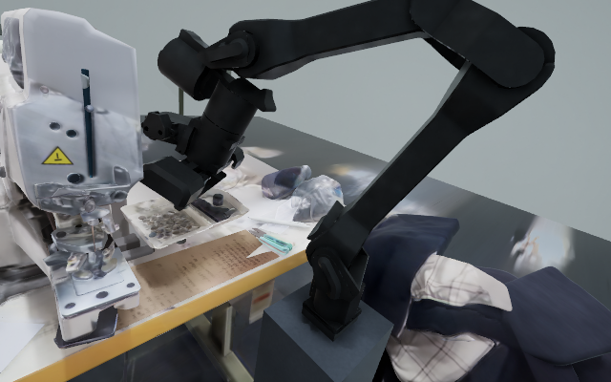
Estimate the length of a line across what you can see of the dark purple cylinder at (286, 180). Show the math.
Real size ≈ 6.5 cm
Endpoints: (282, 169), (290, 191)
Size in the image = √((290 - 282)² + (191 - 169)²) = 23 px
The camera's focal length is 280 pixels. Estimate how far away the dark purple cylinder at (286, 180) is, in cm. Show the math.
Distance from the camera = focal length × real size / size in the image = 280 × 6.5 / 23 = 79.1 cm
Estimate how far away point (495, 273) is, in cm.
84.5
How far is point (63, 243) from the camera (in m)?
0.265
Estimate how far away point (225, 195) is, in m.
0.540
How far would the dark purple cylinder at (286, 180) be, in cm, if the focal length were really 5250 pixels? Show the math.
Distance from the camera = focal length × real size / size in the image = 5250 × 6.5 / 23 = 1483.7 cm
